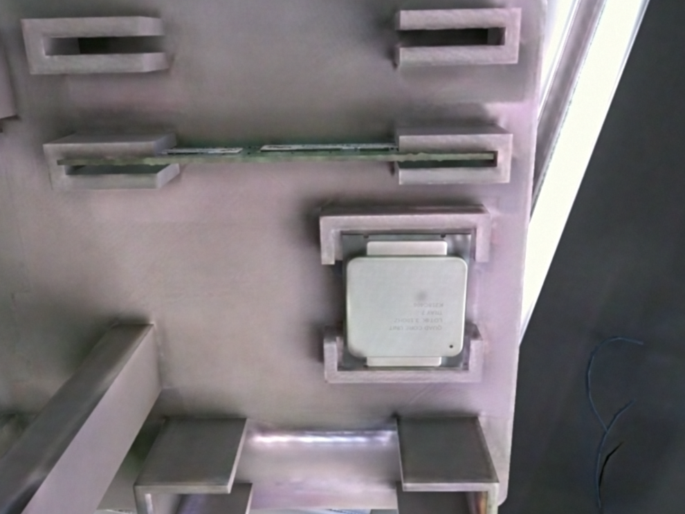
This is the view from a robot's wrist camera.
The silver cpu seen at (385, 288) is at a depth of 0.216 m.
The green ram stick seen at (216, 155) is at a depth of 0.193 m.
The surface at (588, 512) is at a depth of 1.304 m.
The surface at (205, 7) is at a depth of 0.201 m.
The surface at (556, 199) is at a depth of 0.228 m.
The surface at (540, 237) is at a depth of 0.233 m.
